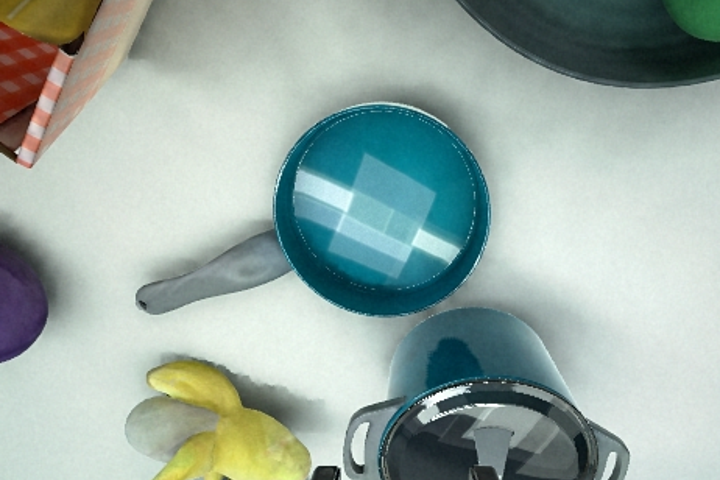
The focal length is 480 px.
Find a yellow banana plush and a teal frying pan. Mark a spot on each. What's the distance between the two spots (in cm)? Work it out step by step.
Yellow banana plush: pixel (225, 430), depth ~ 30.1 cm
Teal frying pan: pixel (382, 186), depth ~ 26.5 cm
Difference across the image ~ 17.6 cm
Depth difference = 30.1 - 26.5 = 3.6 cm
Straight-line distance = sqrt(difference across the image**2 + depth difference**2) = sqrt(17.6**2 + 3.6**2) = 18.0 cm
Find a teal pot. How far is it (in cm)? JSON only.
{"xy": [435, 356], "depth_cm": 25.6}
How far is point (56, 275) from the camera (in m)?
0.298
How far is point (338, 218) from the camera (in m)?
0.275
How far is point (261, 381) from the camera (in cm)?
33.2
